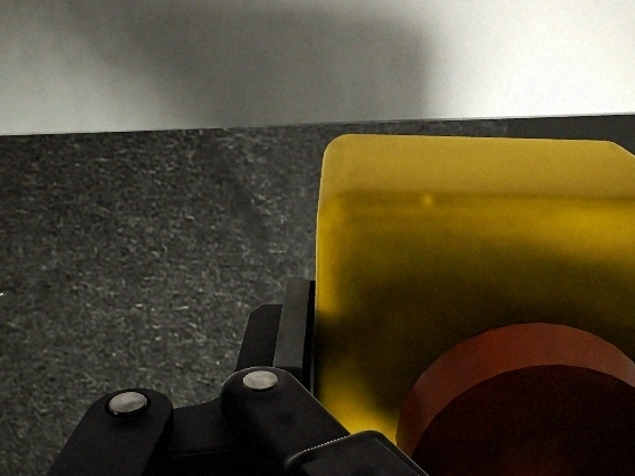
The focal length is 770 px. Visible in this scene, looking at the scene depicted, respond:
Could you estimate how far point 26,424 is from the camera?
3.731 ft

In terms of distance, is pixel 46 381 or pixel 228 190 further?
pixel 46 381

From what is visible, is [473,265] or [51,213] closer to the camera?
[473,265]

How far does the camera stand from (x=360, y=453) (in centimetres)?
9.3

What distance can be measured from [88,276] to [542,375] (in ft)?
3.368

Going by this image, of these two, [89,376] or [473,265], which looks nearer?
[473,265]

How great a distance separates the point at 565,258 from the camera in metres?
0.131

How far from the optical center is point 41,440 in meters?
1.143

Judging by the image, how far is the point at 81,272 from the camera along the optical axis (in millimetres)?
1070

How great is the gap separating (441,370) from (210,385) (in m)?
1.022

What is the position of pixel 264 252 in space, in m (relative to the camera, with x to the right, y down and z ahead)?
(-0.073, 0.020, 1.049)

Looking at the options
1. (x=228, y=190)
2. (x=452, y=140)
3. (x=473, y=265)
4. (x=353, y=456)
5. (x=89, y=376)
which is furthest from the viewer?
(x=89, y=376)

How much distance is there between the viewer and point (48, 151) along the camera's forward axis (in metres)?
1.028

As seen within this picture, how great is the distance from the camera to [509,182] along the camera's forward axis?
0.138 metres

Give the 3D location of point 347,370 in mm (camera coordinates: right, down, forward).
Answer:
(5, 24, 139)

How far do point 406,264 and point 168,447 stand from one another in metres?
0.050

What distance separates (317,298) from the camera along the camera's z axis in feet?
0.457

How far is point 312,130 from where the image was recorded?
1.002 metres

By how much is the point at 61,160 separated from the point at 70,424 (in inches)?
15.36

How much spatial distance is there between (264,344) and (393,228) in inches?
1.24

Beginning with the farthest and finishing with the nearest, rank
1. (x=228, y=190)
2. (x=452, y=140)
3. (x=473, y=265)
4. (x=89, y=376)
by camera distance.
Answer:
(x=89, y=376) → (x=228, y=190) → (x=452, y=140) → (x=473, y=265)

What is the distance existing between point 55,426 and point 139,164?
1.370ft

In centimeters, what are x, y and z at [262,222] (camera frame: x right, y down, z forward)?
(-7.3, -2.1, 103.8)
